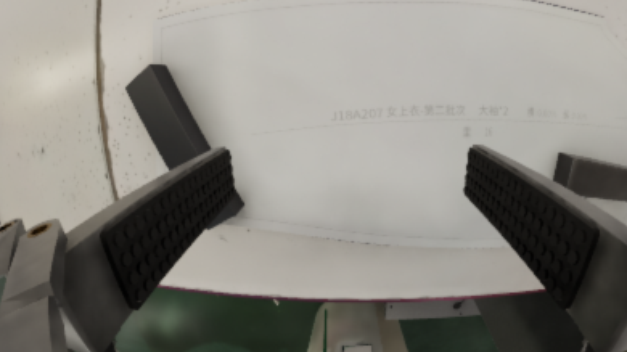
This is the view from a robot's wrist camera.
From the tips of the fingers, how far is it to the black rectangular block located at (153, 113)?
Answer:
about 18.6 cm
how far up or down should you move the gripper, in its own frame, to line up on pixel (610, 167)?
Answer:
1.4 cm down
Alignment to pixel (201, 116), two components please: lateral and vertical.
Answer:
12.8 cm to the left, 1.3 cm up
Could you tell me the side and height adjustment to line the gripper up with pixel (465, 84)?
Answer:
9.6 cm to the right, 4.0 cm up
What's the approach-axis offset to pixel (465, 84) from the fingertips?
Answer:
about 11.7 cm
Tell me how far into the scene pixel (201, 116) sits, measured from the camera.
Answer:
about 23.4 cm
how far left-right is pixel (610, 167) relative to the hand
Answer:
26.3 cm to the right
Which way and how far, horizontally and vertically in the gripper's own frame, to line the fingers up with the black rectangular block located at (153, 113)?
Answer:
16.2 cm to the left, 2.3 cm up
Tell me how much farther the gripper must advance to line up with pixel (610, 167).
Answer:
about 9.1 cm
